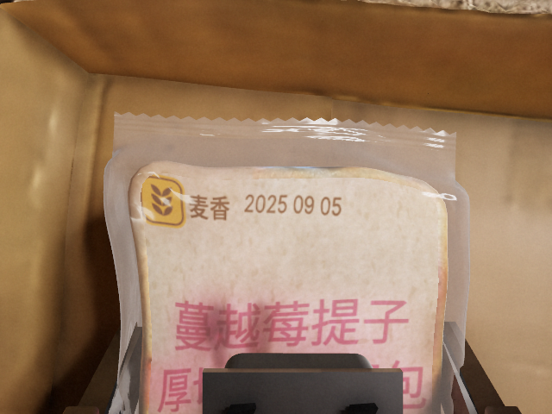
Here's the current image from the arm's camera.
Please give distance of pixel (x=479, y=266) from pixel (x=500, y=104). (Unit: inches) Just the number.
Answer:
2.0
If I'm looking through this camera, how far away is pixel (x=479, y=266)? (Unit: inches) Just the number.
Answer:
7.6
For this image, determine the depth of pixel (x=104, y=298). (Unit: inches) Just the number.
Answer:
7.6
From the camera, how far is pixel (x=184, y=51)? (Unit: inches) Just the number.
Answer:
6.6
